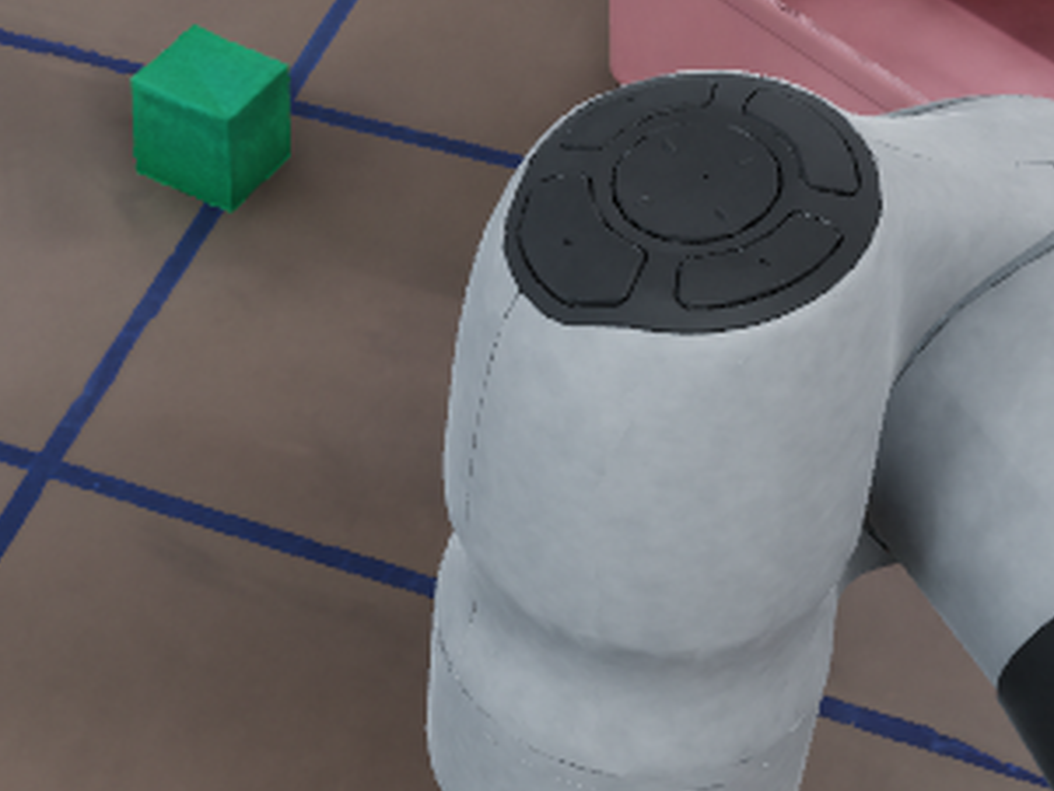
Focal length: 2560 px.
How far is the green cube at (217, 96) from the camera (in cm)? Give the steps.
Actual size ≈ 6.7 cm
Endpoints: (178, 190), (240, 45)
Apparent size = √((240 − 178)² + (190 − 45)²) = 158 px
Distance = focal length × actual size / apparent size = 2560 × 6.7 / 158 = 108.6 cm
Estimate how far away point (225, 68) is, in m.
1.084
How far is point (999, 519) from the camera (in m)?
0.498
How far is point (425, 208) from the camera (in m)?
1.087
